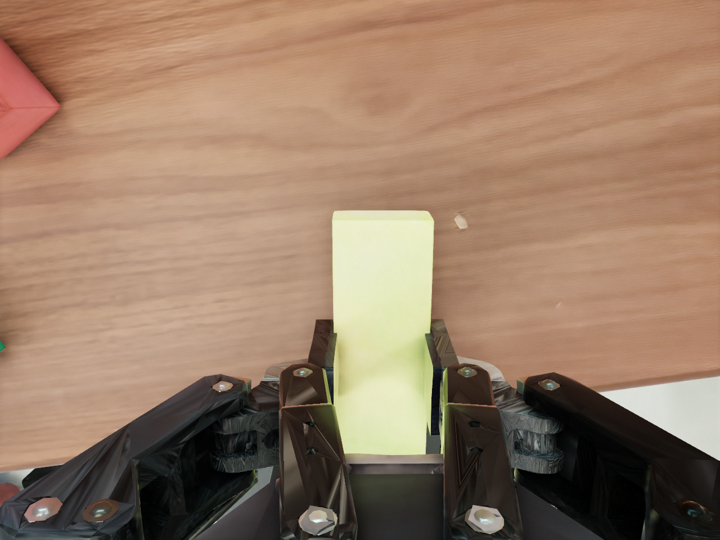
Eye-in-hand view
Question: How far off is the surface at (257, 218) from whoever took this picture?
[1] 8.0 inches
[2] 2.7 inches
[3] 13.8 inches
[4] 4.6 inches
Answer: [1]

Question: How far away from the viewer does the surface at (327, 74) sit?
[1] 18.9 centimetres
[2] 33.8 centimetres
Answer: [1]

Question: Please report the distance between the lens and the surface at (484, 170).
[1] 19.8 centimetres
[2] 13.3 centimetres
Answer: [1]

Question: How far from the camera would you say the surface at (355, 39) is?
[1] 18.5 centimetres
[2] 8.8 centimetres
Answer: [1]

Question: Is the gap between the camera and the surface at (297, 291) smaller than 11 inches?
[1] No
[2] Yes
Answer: [2]

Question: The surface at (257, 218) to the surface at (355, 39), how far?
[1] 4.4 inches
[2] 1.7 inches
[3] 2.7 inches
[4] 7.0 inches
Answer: [3]

